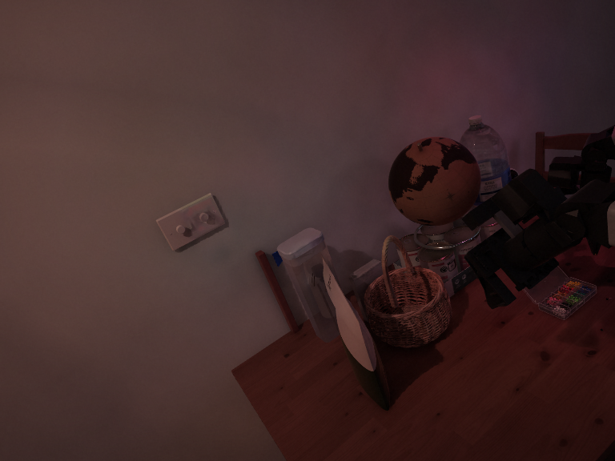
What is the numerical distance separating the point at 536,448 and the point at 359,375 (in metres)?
0.353

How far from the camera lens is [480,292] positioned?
1.119m

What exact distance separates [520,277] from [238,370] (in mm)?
818

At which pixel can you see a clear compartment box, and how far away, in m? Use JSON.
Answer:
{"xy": [544, 289], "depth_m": 1.013}

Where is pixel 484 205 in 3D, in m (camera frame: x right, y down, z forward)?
(0.281, -0.040, 0.654)

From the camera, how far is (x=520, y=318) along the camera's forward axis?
3.261ft

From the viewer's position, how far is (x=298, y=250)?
3.352ft

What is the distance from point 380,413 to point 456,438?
0.165 metres

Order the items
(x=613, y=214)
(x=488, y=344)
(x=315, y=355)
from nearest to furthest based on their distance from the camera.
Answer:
(x=613, y=214) < (x=488, y=344) < (x=315, y=355)

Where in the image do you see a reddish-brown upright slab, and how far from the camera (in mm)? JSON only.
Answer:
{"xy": [265, 262], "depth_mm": 1130}

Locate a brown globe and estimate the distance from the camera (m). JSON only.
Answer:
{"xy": [433, 198], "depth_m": 1.037}

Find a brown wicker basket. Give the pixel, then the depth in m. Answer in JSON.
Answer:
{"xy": [438, 310], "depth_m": 0.983}

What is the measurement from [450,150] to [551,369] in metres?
0.542

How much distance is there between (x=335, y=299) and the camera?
92.2 cm

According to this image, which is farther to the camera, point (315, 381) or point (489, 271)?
point (315, 381)

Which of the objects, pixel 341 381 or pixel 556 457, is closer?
pixel 556 457

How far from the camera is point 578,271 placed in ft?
3.485

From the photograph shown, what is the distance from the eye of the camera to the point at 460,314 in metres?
1.073

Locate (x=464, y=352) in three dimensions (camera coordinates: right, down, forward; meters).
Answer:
(0.365, 0.285, 0.962)

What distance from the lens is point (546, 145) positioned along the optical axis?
1478 mm

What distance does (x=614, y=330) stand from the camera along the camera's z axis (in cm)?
87.9
